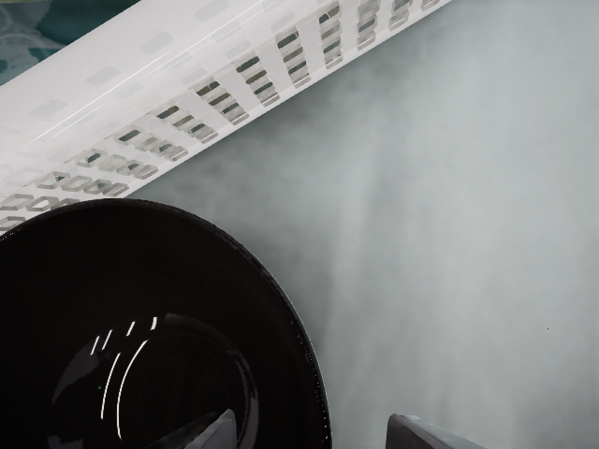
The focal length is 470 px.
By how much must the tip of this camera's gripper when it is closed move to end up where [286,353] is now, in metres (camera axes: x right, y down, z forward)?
(-0.006, 0.001, 0.045)

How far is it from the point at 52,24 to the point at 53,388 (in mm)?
130

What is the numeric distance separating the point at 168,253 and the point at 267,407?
5.7 cm

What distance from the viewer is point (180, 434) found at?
0.071 metres

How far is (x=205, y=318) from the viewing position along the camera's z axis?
0.519 feet

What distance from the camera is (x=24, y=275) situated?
0.133 m

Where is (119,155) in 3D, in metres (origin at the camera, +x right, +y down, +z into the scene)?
(-0.052, -0.020, 0.136)

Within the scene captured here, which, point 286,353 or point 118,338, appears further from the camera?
point 118,338

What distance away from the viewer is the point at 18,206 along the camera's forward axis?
0.132m

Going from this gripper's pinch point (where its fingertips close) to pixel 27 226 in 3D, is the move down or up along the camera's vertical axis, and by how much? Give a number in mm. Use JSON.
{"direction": "up", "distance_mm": 35}

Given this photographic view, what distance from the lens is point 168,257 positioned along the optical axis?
0.471 ft

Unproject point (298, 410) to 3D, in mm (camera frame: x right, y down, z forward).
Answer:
(0, 53, 135)

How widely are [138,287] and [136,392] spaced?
3.7 centimetres

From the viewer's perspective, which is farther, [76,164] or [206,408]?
[206,408]

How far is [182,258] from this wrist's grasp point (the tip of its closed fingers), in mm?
68

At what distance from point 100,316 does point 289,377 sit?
0.221ft

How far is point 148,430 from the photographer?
0.516 feet

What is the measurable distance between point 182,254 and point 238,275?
2.1 cm

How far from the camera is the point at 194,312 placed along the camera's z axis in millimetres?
159

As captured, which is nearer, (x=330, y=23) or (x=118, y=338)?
(x=330, y=23)

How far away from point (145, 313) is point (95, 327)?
1.7cm

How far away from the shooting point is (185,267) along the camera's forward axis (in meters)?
0.147

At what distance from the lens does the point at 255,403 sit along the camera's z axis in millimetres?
151

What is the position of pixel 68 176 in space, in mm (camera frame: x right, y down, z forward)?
(-63, -13, 129)

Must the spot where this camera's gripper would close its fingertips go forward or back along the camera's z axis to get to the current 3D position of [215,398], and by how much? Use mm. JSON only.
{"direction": "forward", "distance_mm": 63}
